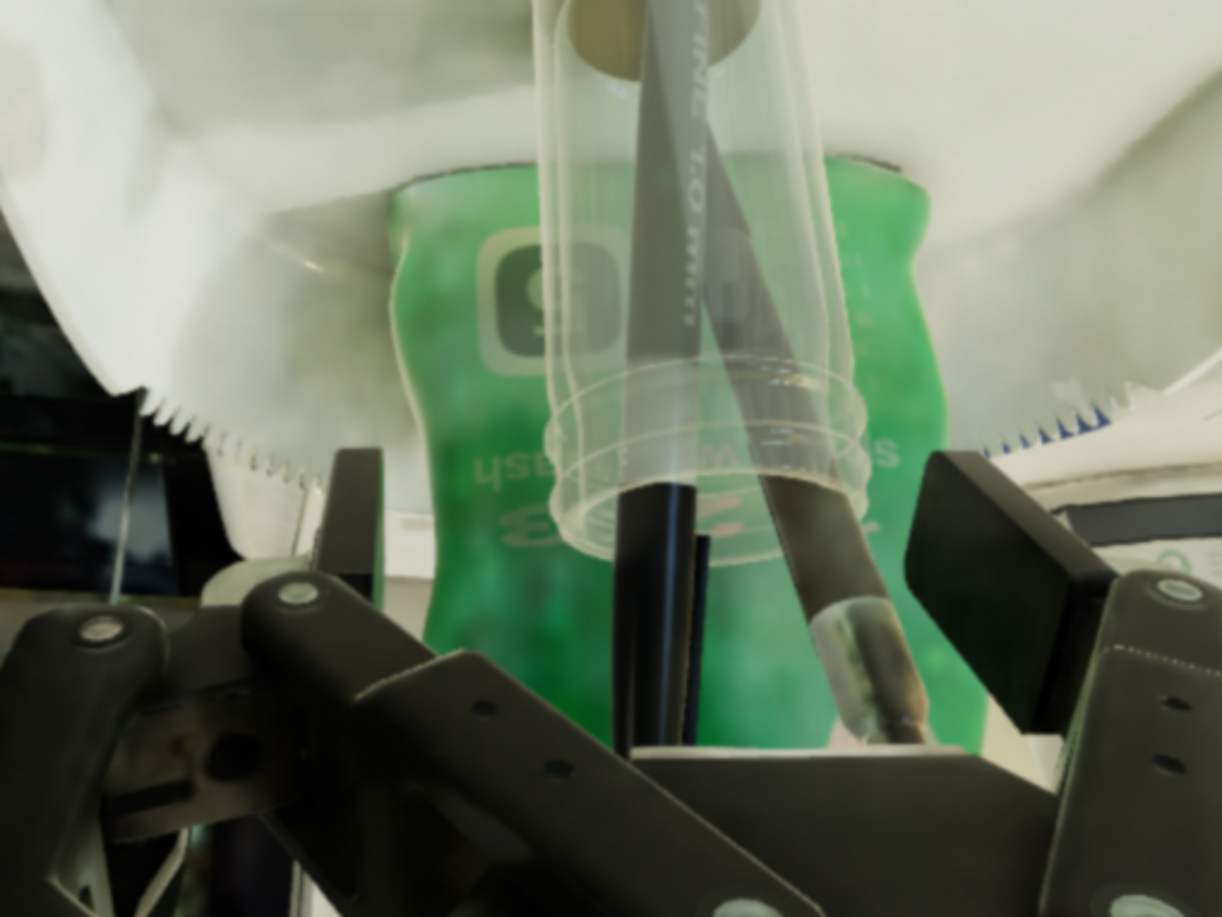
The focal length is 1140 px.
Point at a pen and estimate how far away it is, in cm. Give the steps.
Position in the image: (879, 709)
Edges: (806, 620), (888, 591)
Apparent size = √((888 - 806)² + (620 - 591)²) = 87 px
Real size ≈ 1.0 cm
Depth = focal length × real size / apparent size = 1140 × 1.0 / 87 = 13.1 cm
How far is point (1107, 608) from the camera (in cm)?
11.5
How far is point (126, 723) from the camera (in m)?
0.099
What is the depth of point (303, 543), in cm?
47.8
